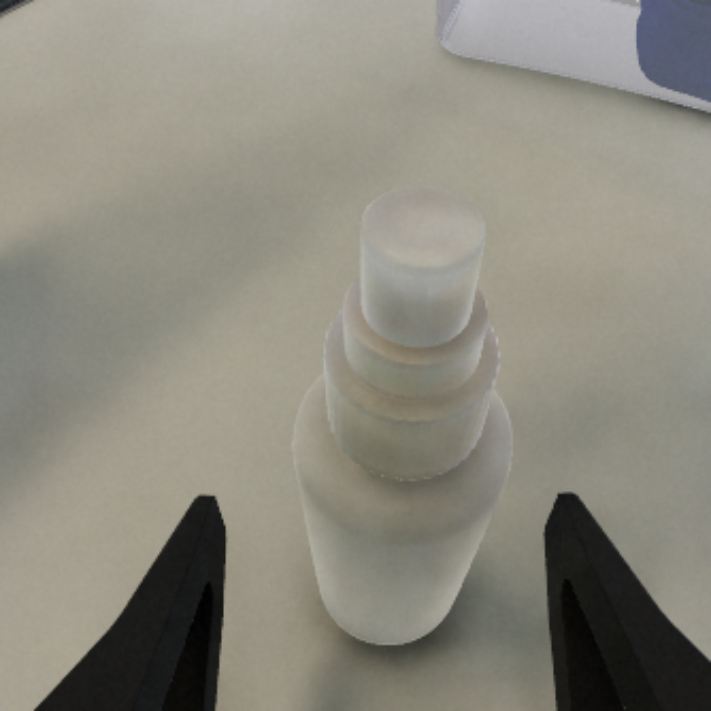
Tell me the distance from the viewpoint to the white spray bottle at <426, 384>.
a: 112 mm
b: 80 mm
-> b
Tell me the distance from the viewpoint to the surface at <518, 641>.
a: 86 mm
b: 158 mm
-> b
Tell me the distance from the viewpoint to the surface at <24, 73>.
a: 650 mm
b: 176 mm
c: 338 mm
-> c
